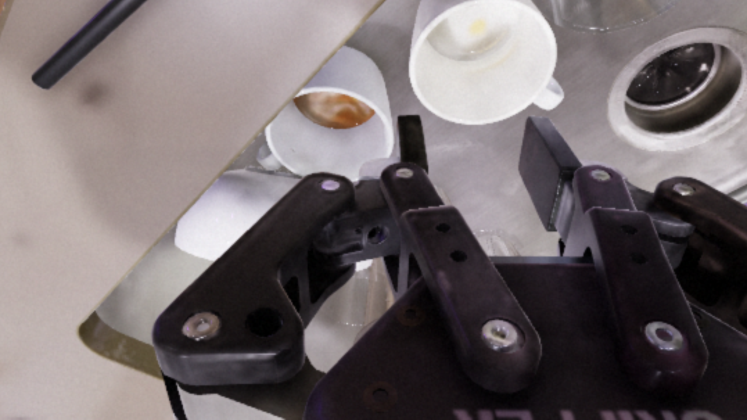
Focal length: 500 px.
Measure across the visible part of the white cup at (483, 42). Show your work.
Physical size ≈ 8.4 cm
Endpoints: (410, 55), (552, 31)
Apparent size = √((552 − 410)² + (55 − 31)²) = 144 px
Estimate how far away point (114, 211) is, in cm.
23.9
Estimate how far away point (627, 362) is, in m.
0.07
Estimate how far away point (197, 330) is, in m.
0.08
